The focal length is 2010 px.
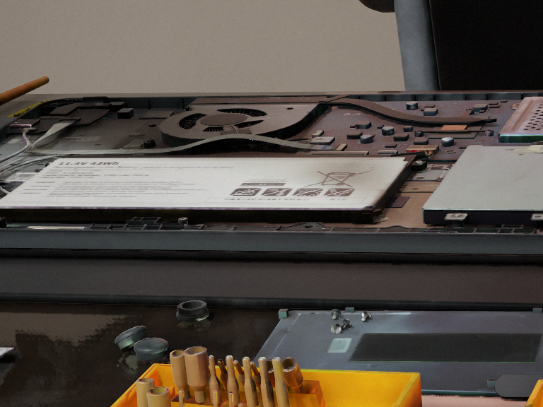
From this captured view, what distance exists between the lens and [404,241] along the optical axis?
856 mm

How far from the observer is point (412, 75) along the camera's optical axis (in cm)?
132.3

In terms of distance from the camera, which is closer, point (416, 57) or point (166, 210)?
point (166, 210)

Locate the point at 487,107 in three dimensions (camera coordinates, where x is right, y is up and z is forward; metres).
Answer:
(0.114, 0.051, 1.061)

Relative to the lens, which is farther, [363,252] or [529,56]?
[529,56]

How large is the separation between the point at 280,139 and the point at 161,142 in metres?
0.07

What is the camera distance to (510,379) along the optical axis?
72.1cm

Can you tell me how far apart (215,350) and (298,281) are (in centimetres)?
7.1

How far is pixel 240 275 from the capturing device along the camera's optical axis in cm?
86.6

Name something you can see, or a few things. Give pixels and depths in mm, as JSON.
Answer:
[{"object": "pale grey rectangular plate", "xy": [494, 189], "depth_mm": 897}, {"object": "orange handled brush", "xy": [35, 84], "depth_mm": 1246}]

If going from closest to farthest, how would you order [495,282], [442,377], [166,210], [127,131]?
[442,377] < [495,282] < [166,210] < [127,131]

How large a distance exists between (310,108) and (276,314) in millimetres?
266

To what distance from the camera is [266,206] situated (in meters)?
0.91

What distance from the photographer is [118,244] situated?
0.90m

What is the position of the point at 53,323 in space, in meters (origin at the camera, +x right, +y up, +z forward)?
(-0.091, -0.050, 0.841)

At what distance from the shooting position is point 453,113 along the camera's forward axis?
41.67 inches

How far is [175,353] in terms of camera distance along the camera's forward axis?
693mm

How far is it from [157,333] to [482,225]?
158 millimetres
